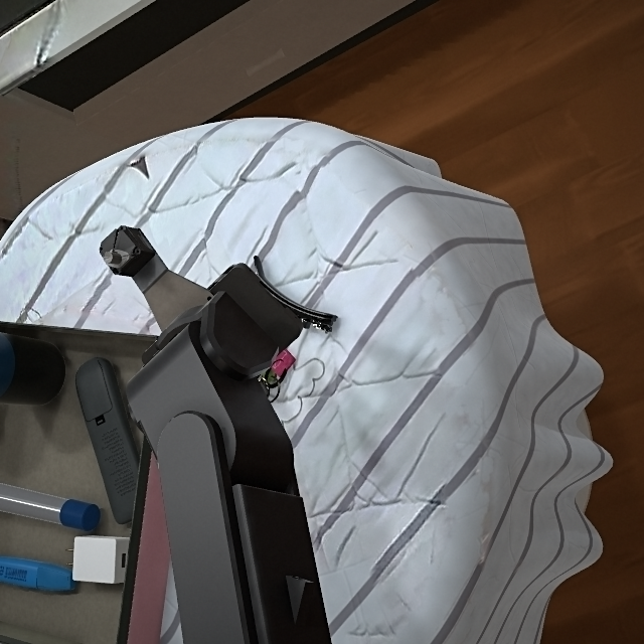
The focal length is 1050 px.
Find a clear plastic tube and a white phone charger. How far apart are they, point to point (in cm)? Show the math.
Clear plastic tube: pixel (19, 497), depth ≈ 98.7 cm
White phone charger: pixel (95, 553), depth ≈ 93.7 cm
Gap across the image ≈ 9.2 cm
Depth gap = 98.7 − 93.7 = 5.0 cm
Straight-line distance = √(gap across the image² + depth gap²) = √(9.2² + 5.0²) = 10.5 cm
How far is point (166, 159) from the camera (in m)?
0.992
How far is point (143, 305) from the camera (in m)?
0.983
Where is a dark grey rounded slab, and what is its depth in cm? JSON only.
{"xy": [118, 432], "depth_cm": 95.1}
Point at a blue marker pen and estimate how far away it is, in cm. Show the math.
Pixel: (11, 575)
Opposite edges: (17, 584), (21, 558)
Apparent size = √((21 − 17)² + (584 − 558)²) = 26 px
True size ≈ 2.4 cm
Distance = focal length × true size / apparent size = 1050 × 2.4 / 26 = 96.9 cm
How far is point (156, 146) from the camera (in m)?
1.005
